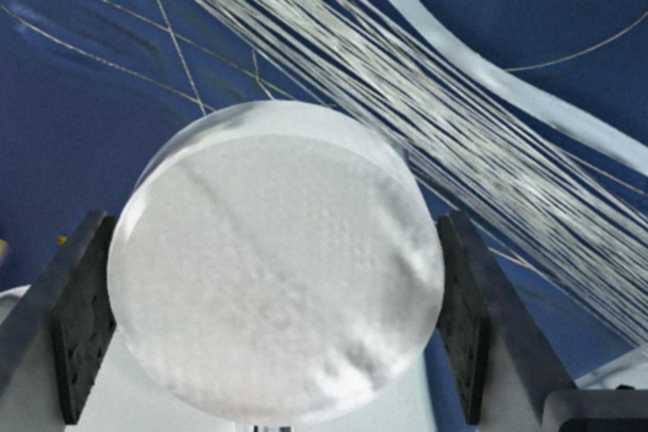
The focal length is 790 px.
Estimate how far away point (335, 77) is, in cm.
31.7
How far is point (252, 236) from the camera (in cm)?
15.8
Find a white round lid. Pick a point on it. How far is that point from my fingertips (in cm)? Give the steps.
Where the fingertips would meet: pixel (277, 262), depth ~ 18.0 cm
White round lid: pixel (304, 313), depth ~ 16.5 cm
Ahead = object depth - fingertip depth = 16.5 - 18.0 = -1.5 cm
Right of the fingertips ~ 0.6 cm
Down from the fingertips ~ 1.0 cm
Total distance = sqrt(ahead**2 + right**2 + down**2) = sqrt((-1.5)**2 + 0.6**2 + 1.0**2) = 1.9 cm
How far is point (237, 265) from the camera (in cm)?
16.1
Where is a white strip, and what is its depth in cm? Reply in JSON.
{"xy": [401, 0], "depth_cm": 30.2}
